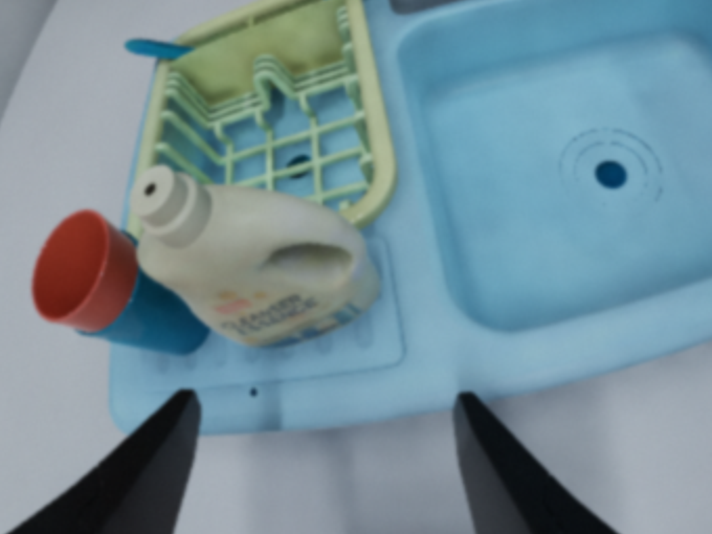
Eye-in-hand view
Prompt: On which side, left or right, of the fingers is the red tumbler?
Response: left

Prompt: does the gripper's pointing line pass within 3 centimeters of the yellow green dish rack at (313,47)
(Y/N)
Response: N

Prompt: How far do I need to slide sideways to line up with the surface at (250,189)?
Response: left 1.9 centimeters

Prompt: what's the forward distance to the red tumbler from the fingertips along the tool axis
Response: 5.0 centimeters

